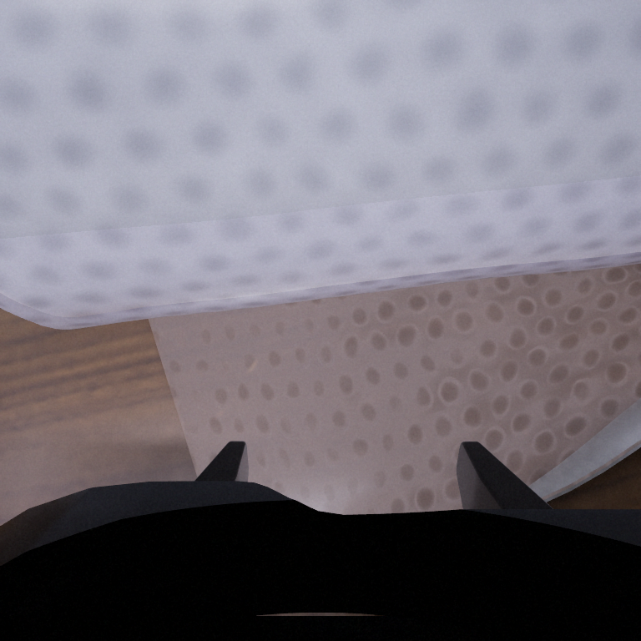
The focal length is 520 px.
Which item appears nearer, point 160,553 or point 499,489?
point 160,553

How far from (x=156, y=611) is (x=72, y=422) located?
0.586ft

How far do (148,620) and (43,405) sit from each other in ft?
0.603

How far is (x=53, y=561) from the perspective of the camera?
0.019 m

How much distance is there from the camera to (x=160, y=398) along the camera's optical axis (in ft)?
0.575

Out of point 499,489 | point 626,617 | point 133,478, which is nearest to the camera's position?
point 626,617

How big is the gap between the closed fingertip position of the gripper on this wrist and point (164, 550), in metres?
0.112

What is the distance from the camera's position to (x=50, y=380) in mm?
177

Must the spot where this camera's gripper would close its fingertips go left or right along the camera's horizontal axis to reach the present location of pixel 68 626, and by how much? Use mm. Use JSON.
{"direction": "left", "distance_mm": 15}

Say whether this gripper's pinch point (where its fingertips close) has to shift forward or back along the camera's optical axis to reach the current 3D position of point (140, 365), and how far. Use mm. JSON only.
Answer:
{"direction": "forward", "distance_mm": 50}

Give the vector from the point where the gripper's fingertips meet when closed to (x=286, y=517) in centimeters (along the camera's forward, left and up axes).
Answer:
(-10.9, 0.9, 2.7)

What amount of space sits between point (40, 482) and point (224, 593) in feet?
0.601

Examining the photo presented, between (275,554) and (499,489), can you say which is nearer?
(275,554)

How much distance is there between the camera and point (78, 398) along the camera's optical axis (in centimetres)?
17.5

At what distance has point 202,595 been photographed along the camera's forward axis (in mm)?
16

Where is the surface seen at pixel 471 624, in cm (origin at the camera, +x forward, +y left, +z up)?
(1.5, -0.4, -0.9)

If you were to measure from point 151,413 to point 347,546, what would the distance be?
0.169 meters

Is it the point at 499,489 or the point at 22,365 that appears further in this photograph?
the point at 22,365

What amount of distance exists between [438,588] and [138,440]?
0.172 m

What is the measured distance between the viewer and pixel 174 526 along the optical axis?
1.9cm

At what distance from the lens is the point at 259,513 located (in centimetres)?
1.9

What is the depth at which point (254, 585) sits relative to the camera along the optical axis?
0.056ft

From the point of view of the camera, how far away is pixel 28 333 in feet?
0.591

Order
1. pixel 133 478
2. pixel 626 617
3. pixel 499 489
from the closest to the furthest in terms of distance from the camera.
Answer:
pixel 626 617 → pixel 499 489 → pixel 133 478

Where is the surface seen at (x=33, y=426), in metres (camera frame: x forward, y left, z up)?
(0.174, 0.097, -0.036)

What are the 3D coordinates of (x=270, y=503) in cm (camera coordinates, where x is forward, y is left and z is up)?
(1.9, 0.2, -0.7)

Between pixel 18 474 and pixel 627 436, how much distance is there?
195mm
